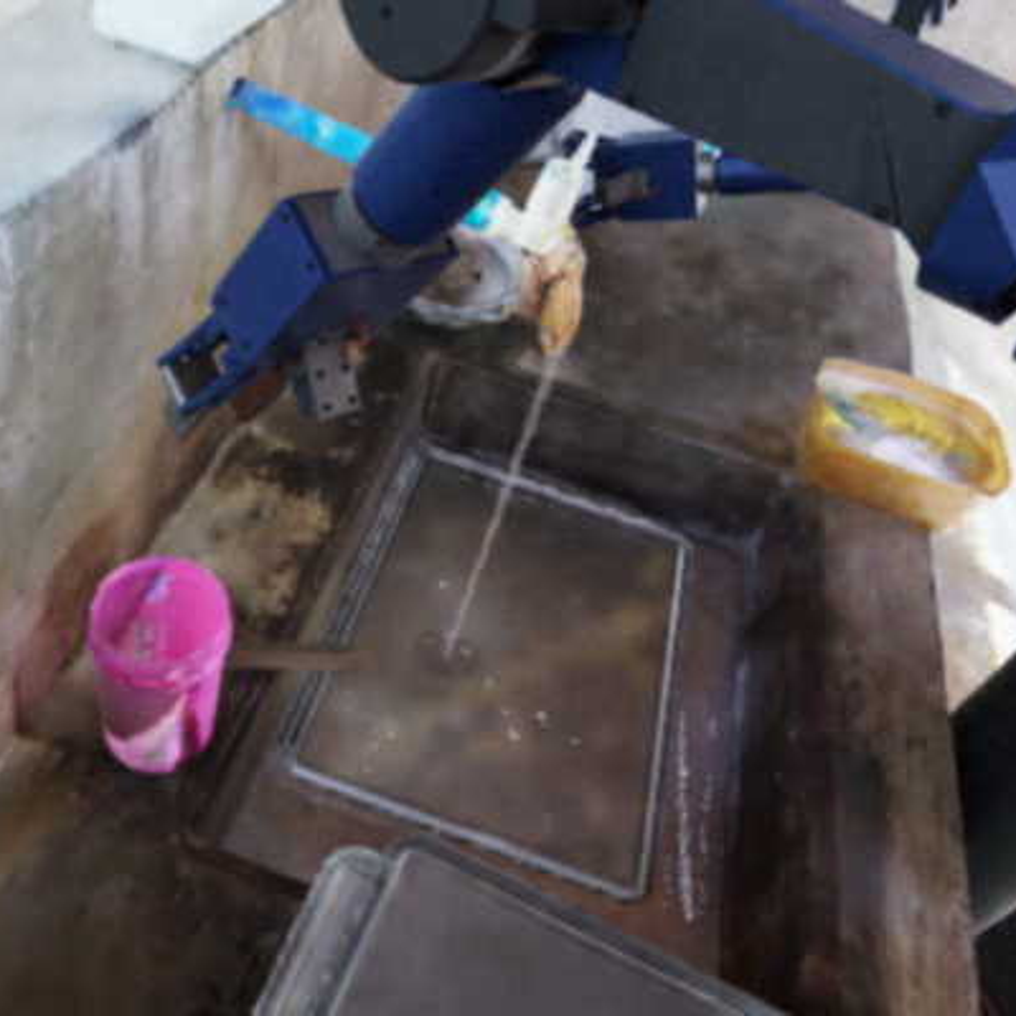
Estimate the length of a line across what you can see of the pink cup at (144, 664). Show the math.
Actual size: about 7.8 cm
Opposite edges: (97, 664), (223, 664)
Apparent size = 223 - 97 = 126 px
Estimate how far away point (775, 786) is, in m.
0.82
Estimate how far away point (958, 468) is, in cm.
103.4
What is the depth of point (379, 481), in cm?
100.2
